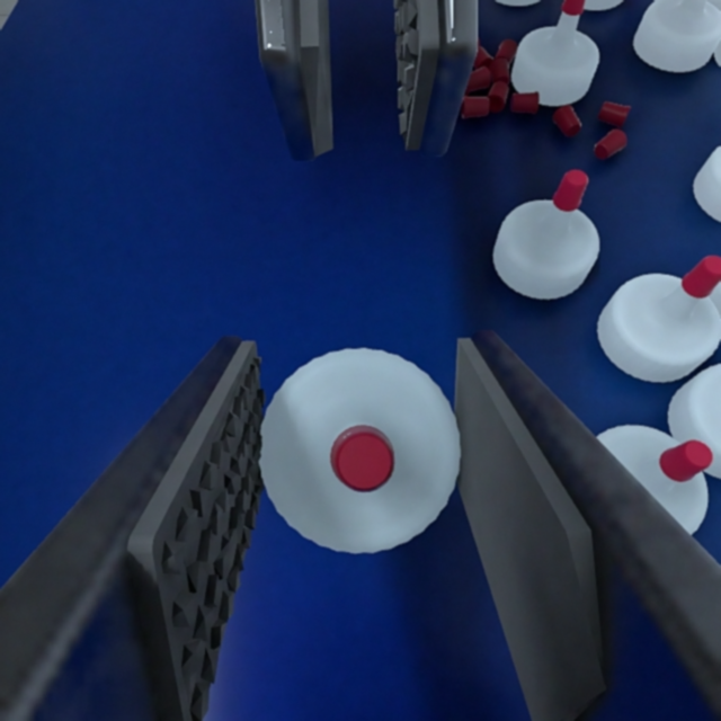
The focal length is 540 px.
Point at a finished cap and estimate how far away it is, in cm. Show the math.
Position in the image: (685, 332)
Edge pixels: (627, 373), (685, 292)
Span in the image = √((685 − 627)² + (373 − 292)²) = 100 px
Physical span ≈ 3.1 cm
Depth = focal length × physical span ÷ span in the image = 540 × 3.1 ÷ 100 = 16.7 cm
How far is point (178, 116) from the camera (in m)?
0.232
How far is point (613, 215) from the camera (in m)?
0.202
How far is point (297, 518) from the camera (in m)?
0.085
